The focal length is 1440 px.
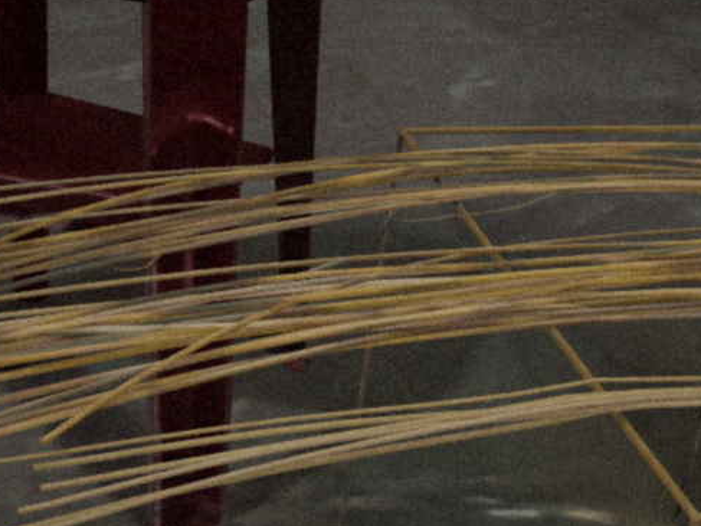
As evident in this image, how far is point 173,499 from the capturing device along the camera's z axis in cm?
105.2

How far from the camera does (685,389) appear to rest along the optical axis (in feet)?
1.519

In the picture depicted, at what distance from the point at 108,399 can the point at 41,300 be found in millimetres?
969

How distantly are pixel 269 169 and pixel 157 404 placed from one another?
0.466m

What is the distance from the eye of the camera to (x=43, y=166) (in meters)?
1.126

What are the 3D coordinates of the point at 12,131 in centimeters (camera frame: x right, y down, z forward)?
(-27.7, -10.7, 118.3)

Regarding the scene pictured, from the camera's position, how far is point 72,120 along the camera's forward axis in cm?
121.7

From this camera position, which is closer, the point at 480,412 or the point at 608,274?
the point at 480,412

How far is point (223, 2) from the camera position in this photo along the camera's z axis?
966mm

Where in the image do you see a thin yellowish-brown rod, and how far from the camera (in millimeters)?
(658, 471), 431 millimeters

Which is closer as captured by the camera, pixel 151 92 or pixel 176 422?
pixel 151 92

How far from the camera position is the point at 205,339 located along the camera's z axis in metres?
0.474

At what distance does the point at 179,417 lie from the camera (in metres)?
1.035

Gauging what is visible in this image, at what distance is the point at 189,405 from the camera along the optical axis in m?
1.034

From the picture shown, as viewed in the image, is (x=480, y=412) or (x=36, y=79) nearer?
(x=480, y=412)

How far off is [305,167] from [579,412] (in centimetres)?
19.6

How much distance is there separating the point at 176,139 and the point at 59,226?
0.135 m

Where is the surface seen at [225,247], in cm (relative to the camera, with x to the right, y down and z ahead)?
(-8.8, -1.1, 101.6)
